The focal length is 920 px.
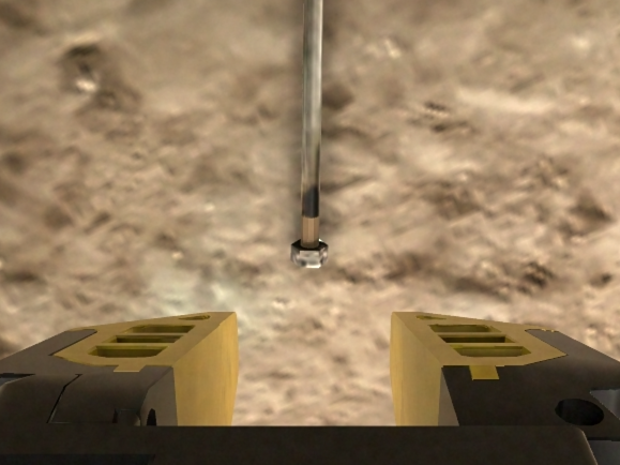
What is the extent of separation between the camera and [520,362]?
0.125 metres

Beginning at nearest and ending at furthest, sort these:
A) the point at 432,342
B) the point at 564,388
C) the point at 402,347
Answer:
the point at 564,388 → the point at 432,342 → the point at 402,347

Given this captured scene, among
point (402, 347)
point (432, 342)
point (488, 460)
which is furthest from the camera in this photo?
point (402, 347)

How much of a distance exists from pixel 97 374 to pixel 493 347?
59 millimetres

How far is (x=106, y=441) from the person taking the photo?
0.330ft

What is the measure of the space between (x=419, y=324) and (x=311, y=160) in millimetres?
97

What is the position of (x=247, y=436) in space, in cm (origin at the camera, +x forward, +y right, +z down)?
(10.1, -0.7, 2.2)

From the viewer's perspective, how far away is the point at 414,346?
0.150 m

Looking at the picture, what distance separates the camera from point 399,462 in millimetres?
97

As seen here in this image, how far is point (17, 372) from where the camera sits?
120mm

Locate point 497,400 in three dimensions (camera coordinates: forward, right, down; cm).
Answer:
(11.6, 2.4, 2.1)

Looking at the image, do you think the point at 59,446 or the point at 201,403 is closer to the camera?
the point at 59,446

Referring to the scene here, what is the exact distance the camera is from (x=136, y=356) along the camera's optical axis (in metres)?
0.141

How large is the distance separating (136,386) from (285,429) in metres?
0.020

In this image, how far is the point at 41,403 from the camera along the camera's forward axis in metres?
0.108

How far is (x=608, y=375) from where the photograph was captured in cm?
12.1

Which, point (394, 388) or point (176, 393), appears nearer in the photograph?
point (176, 393)

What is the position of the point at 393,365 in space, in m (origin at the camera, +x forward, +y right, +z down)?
(0.182, 0.017, 0.027)

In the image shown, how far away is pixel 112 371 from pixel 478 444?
0.049 metres

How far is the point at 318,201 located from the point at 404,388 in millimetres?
100

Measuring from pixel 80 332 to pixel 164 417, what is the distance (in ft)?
0.135

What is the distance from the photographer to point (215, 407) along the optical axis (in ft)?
0.528

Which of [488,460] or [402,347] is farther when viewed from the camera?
[402,347]
